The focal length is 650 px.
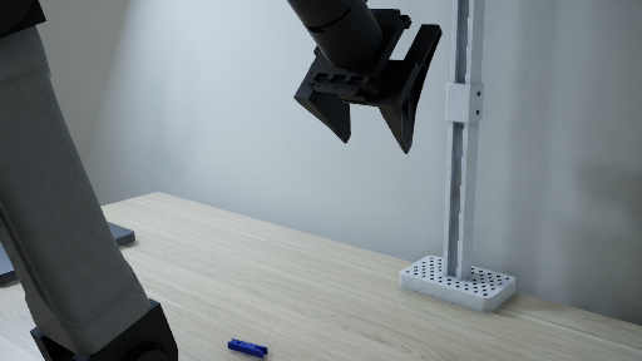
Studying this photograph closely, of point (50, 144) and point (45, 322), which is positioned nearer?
point (50, 144)

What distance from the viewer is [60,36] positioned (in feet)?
4.831

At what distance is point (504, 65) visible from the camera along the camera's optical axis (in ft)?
2.653

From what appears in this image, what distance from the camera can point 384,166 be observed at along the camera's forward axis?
3.151 ft

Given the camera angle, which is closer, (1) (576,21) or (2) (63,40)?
(1) (576,21)

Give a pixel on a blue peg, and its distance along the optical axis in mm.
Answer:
[257,352], 677 mm

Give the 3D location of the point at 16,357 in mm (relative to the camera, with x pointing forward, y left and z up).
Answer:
(685, 319, -186)

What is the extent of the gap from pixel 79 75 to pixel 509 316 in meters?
1.098

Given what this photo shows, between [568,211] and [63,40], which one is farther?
[63,40]

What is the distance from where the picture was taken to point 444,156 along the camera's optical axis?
0.891 metres

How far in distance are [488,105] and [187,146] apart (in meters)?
0.631

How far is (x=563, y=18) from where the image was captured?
2.464 ft

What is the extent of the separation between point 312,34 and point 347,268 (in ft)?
1.366

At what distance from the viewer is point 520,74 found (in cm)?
79.8

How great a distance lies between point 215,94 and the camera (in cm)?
117.2

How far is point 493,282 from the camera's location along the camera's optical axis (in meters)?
0.809

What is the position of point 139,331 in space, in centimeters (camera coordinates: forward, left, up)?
(42.8, 11.9, -9.9)

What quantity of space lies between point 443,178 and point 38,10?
2.117 feet
